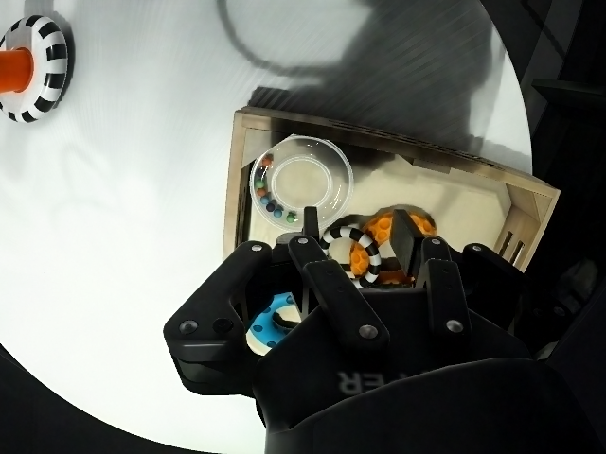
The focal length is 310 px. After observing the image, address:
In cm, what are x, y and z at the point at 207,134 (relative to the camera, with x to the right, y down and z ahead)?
(-7.8, -7.6, 23.8)

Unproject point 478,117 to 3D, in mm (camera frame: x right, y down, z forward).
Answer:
(158, -98, 235)

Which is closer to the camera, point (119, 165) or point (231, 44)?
point (231, 44)

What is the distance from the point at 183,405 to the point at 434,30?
1.918 feet

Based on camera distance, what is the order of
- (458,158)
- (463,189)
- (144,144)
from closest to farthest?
(458,158) → (144,144) → (463,189)

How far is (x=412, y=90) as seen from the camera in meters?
0.23

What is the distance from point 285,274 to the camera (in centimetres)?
12.3

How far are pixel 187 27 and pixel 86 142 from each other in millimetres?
140

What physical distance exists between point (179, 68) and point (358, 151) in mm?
163

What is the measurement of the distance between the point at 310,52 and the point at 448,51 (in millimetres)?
117

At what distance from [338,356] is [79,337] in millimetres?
453

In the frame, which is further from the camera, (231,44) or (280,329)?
(280,329)

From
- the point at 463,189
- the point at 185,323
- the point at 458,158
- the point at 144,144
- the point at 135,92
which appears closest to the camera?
the point at 185,323

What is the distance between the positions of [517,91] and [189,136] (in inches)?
11.83

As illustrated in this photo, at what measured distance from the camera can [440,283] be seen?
92 mm

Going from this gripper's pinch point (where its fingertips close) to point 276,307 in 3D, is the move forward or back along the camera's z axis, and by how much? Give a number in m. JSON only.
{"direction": "forward", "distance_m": 0.111}

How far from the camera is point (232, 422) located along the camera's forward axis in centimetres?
44.1

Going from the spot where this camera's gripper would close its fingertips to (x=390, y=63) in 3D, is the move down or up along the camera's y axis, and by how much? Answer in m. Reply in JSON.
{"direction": "up", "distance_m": 0.127}

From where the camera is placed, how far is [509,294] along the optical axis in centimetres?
9.9

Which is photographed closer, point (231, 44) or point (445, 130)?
point (231, 44)

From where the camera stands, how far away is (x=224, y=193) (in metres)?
0.26

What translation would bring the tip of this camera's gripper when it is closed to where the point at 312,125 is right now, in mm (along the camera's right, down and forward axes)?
(-23, -60, 13)

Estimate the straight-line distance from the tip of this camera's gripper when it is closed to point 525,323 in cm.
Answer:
10.8

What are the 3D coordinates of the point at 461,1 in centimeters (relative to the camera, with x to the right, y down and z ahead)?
(13.4, -19.1, 18.8)

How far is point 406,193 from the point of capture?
10.40 inches

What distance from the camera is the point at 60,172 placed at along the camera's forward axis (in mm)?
243

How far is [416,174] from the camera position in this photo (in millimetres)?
256
